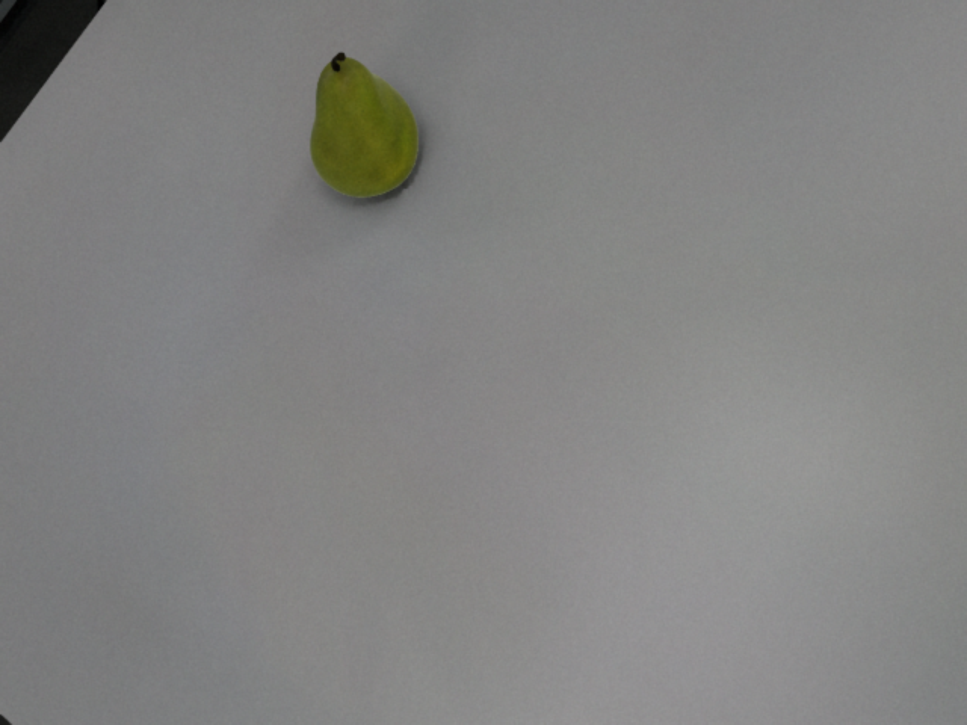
depth of the green pear
I need it in centimetres.
47.6
Find the true width of the green pear. I need it in centimetres.
6.8
